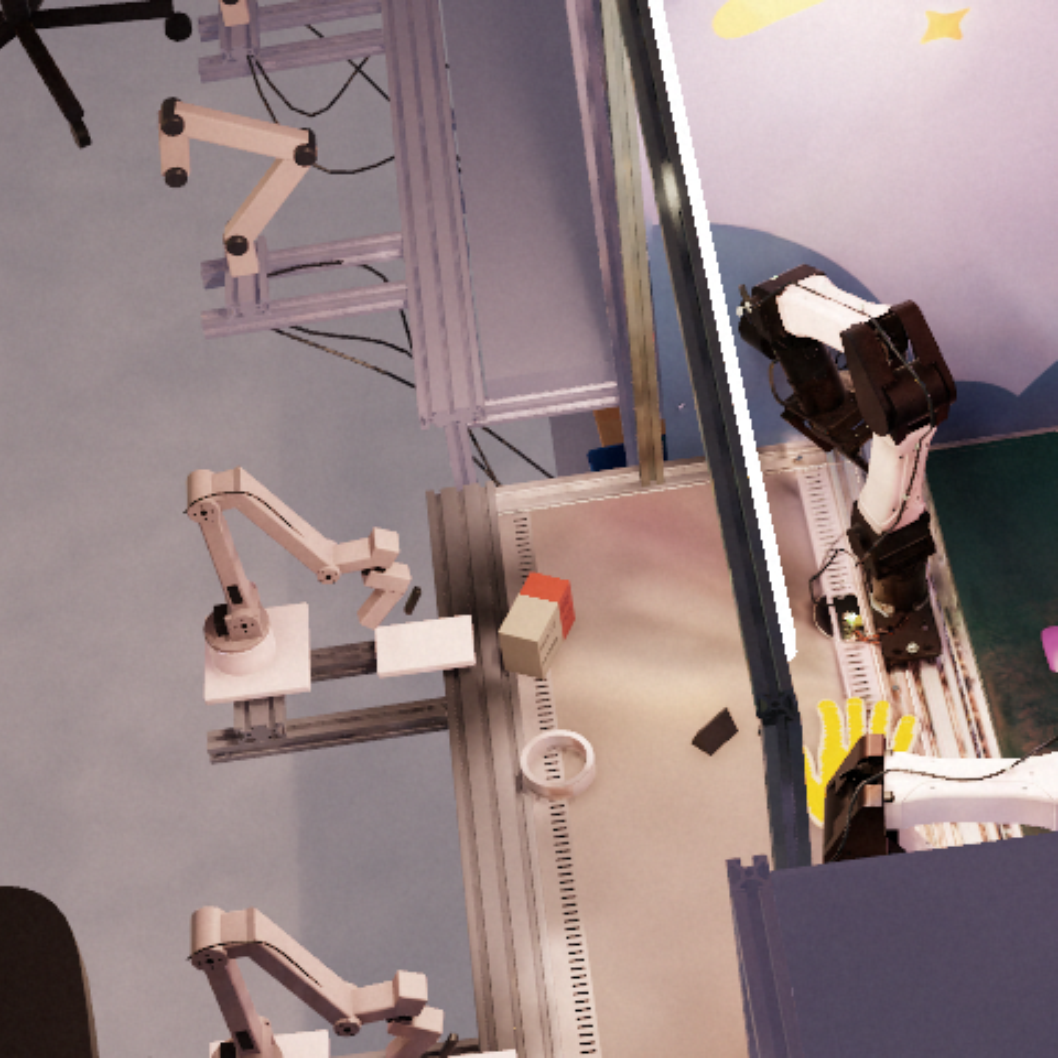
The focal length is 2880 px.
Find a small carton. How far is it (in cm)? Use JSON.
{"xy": [541, 611], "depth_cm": 348.6}
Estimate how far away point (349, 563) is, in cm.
342.3
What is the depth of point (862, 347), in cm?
316.5
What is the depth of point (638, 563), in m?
3.615
